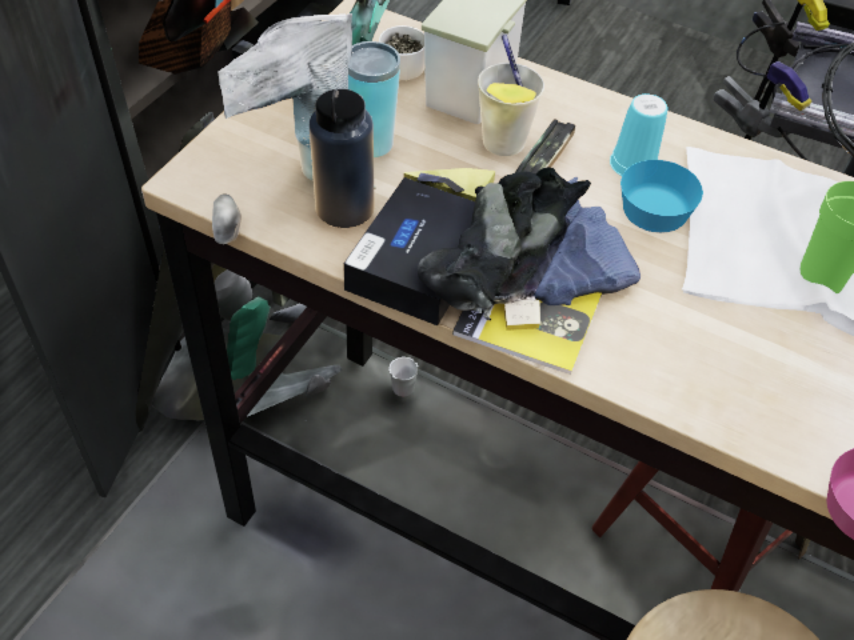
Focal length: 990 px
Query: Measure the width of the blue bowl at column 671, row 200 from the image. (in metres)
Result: 0.12 m
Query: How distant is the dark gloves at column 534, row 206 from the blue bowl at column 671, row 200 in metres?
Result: 0.23 m
